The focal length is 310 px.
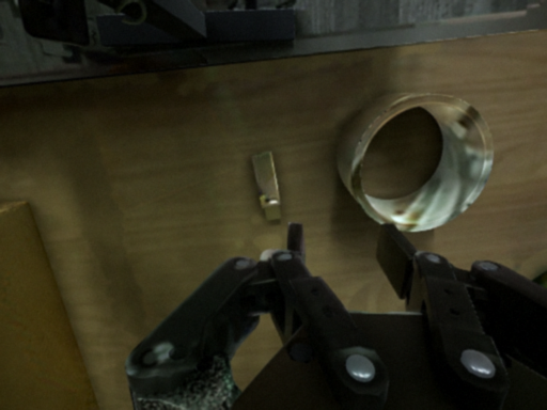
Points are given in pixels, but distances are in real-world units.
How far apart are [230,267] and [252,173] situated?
0.468 feet

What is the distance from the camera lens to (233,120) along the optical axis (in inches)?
9.20

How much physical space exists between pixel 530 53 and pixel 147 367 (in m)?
0.294

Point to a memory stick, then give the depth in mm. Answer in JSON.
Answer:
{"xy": [267, 193], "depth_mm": 246}

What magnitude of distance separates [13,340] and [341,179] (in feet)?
0.924

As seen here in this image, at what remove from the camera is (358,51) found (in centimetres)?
21.7

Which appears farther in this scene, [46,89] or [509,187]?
[509,187]

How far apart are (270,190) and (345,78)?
9.9 centimetres

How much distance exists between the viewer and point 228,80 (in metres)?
0.224

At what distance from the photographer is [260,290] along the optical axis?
0.379ft

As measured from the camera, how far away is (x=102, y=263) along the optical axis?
0.277 metres

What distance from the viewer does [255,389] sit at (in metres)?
0.069

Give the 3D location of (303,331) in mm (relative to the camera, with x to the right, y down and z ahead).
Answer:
(9, 35, 86)

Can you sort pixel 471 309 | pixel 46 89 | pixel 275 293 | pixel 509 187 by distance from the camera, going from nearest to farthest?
pixel 471 309
pixel 275 293
pixel 46 89
pixel 509 187

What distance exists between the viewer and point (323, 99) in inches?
9.00

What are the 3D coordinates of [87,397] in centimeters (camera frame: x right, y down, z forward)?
(-19.3, 20.0, 32.0)

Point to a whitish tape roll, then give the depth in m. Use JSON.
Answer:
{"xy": [457, 127], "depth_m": 0.209}

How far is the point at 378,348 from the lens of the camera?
0.265 feet

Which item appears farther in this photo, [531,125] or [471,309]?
[531,125]
